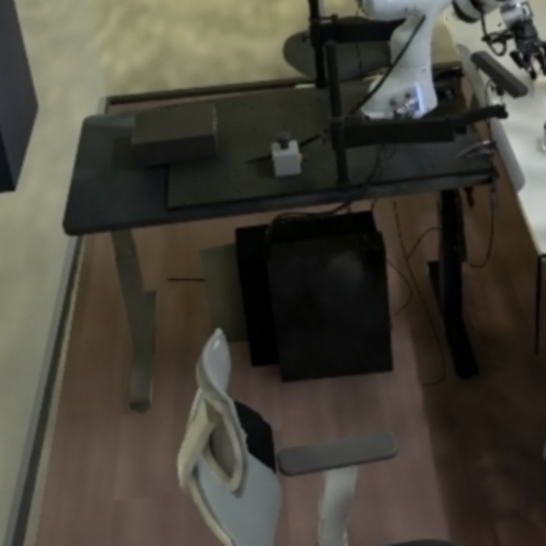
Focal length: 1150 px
sensor-to-dark grey box near x=165, y=131 distance:
10.9 feet.
camera-to-pixel x=76, y=269 distance:
14.0 feet.
pixel x=91, y=185 depth:
10.8 feet.
pixel x=89, y=510 observed depth:
10.8 feet.
camera depth of pixel x=538, y=203:
10.0 feet.
